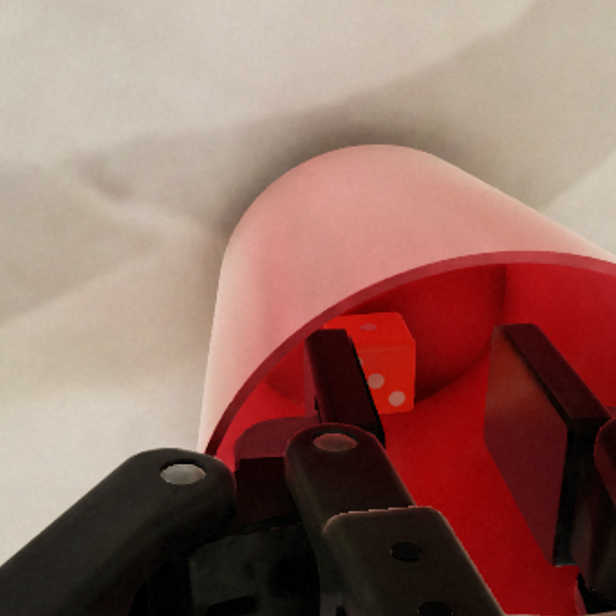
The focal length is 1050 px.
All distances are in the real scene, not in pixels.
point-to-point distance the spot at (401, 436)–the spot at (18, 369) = 7.9 cm.
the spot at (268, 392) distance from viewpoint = 21.1 cm.
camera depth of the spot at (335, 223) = 15.2 cm.
